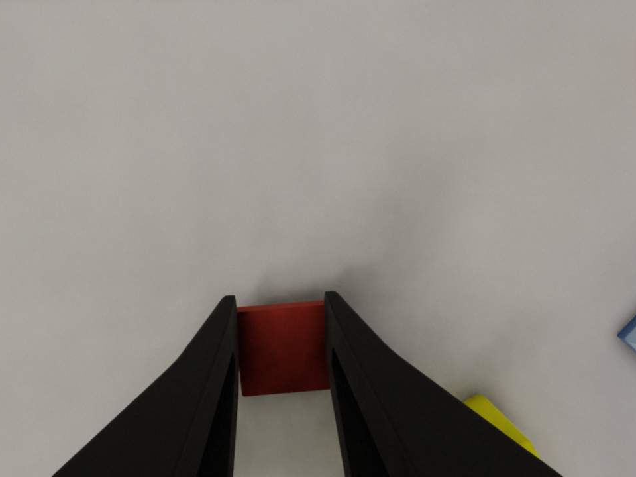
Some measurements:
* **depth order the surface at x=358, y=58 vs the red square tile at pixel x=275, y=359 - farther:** surface at x=358, y=58
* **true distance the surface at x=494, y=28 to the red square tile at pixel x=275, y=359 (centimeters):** 12.9
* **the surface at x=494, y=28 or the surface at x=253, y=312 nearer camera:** surface at x=253, y=312
